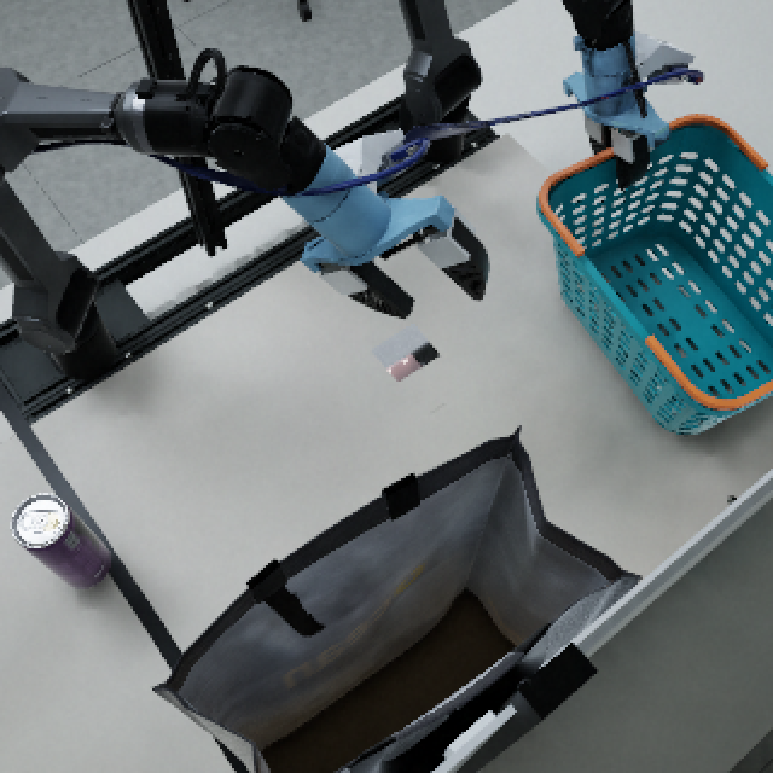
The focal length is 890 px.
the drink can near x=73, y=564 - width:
54mm
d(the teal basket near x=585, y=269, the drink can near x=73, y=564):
622mm
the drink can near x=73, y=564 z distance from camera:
900mm
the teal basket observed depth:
972mm
